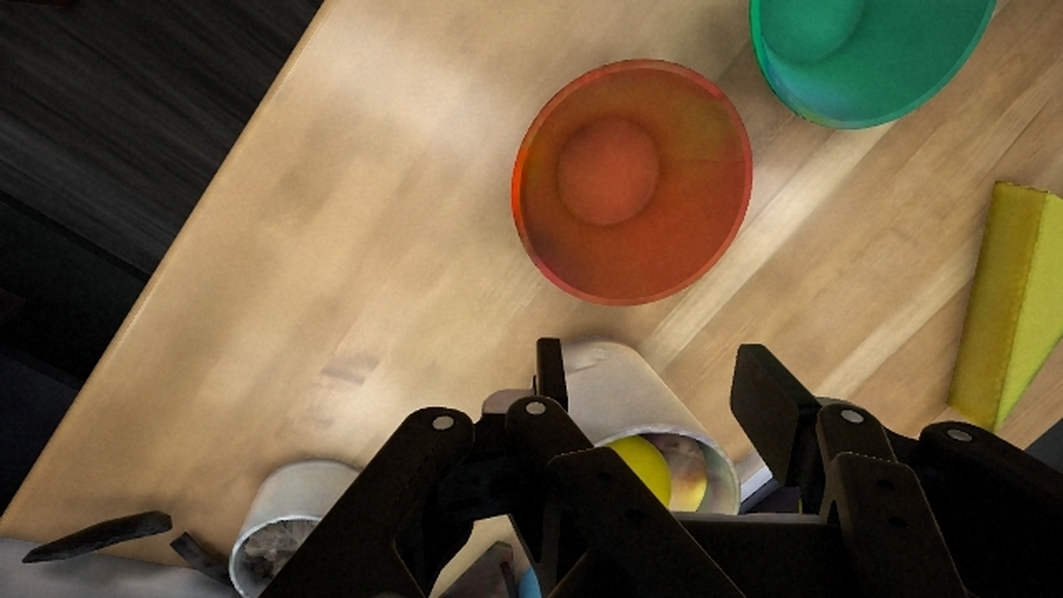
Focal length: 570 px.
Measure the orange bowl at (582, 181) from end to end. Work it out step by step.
Physical size ≈ 12.0 cm
Opposite edges: (631, 59), (631, 305)
Size in pixels = 305 − 59 = 246 px
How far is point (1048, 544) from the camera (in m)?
0.094
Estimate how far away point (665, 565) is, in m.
0.072
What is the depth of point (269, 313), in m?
0.338
